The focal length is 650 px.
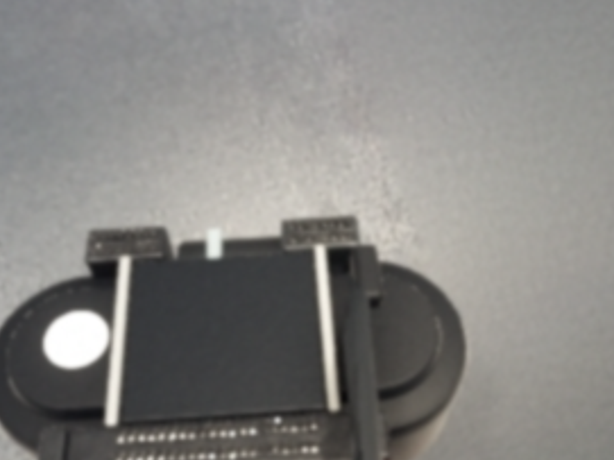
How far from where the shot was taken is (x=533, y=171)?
259 millimetres

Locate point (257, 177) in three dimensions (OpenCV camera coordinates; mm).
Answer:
(-18, -17, 241)

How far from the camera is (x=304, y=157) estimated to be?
0.25 metres

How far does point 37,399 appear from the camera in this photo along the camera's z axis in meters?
0.08

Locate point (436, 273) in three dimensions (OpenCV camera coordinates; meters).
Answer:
(0.048, 0.018, 0.242)

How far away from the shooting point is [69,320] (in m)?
0.09

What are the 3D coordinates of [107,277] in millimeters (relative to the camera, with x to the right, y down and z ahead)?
(-30, 8, 97)

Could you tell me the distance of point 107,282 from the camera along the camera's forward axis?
0.10 meters

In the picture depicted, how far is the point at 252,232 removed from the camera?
235 mm

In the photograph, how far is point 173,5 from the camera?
9.93 inches

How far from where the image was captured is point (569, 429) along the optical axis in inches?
9.25

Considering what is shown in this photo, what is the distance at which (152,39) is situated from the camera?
248 millimetres
